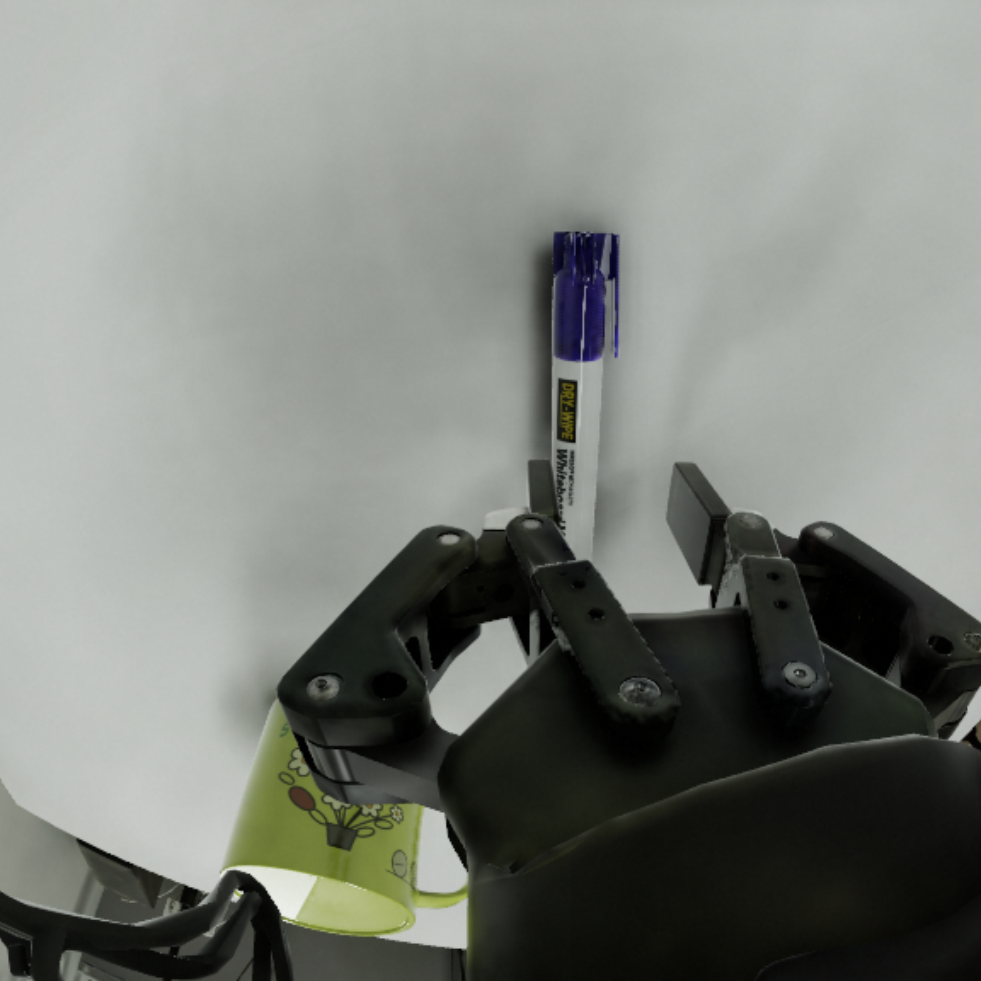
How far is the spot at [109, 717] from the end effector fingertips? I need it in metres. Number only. 0.331
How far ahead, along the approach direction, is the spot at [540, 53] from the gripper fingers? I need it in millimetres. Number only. 15
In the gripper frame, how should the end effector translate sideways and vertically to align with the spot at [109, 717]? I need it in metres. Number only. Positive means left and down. (0.289, 0.160)
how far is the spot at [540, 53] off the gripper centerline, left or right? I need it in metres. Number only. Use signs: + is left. 0.021
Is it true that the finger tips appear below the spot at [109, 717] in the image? no
